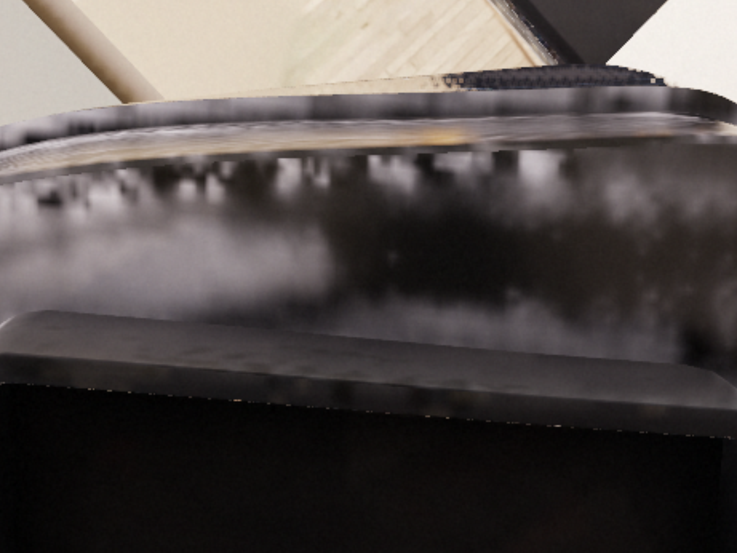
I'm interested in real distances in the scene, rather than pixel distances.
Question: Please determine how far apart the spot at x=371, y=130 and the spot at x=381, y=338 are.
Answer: roughly 0.02 metres

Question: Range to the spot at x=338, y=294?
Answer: roughly 0.10 metres

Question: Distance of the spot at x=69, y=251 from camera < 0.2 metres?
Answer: yes

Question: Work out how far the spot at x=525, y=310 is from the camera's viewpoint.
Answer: roughly 0.10 metres

